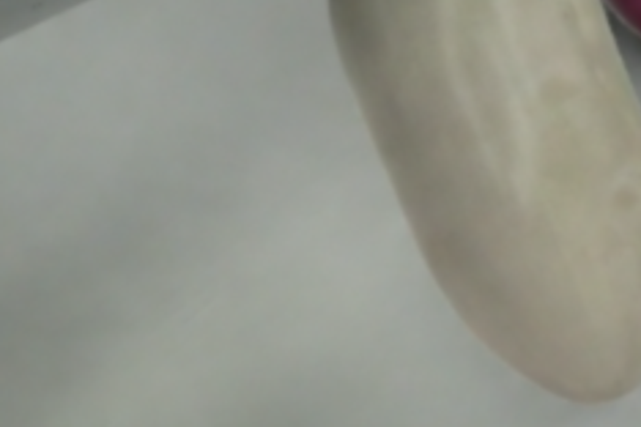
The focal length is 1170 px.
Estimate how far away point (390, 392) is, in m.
0.407
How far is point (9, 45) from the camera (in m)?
0.462
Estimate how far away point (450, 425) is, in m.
0.403
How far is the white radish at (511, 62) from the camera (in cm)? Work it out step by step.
Real size: about 5.6 cm
Edge pixels: (361, 121), (607, 26)
Size in pixels = sqrt((607 - 361)^2 + (121 - 26)^2) = 264 px
Distance from the camera = focal length * real size / size in pixels = 1170 * 5.6 / 264 = 24.8 cm
